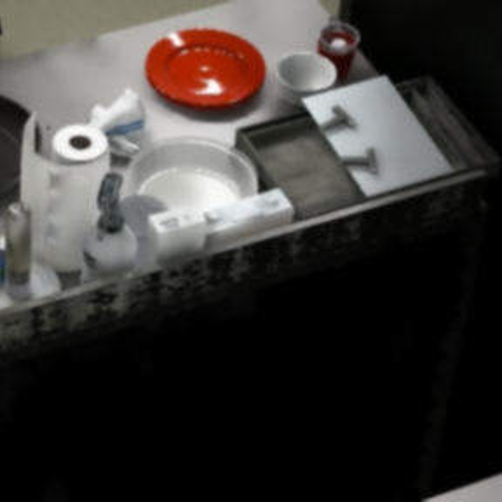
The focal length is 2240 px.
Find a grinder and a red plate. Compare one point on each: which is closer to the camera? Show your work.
Grinder: at (13, 223), depth ≈ 418.9 cm
Red plate: at (220, 63), depth ≈ 484.3 cm
Compare the depths: 418.9 < 484.3
Closer to the camera: grinder
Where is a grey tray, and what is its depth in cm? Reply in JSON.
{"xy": [307, 161], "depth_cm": 457.1}
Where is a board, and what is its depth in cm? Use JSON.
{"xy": [405, 150], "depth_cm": 458.2}
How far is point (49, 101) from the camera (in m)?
4.759
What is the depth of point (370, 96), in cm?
467.2
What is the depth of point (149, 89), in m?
4.799
